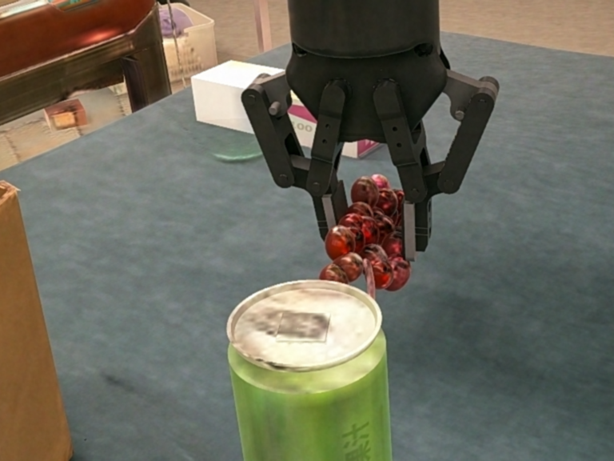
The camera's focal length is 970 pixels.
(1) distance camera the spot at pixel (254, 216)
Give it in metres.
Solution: 0.74 meters.
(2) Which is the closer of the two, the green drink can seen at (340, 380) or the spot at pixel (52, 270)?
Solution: The green drink can seen at (340, 380).
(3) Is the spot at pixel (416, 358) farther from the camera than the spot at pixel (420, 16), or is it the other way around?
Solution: The spot at pixel (416, 358).
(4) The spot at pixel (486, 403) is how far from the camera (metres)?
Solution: 0.52 meters.
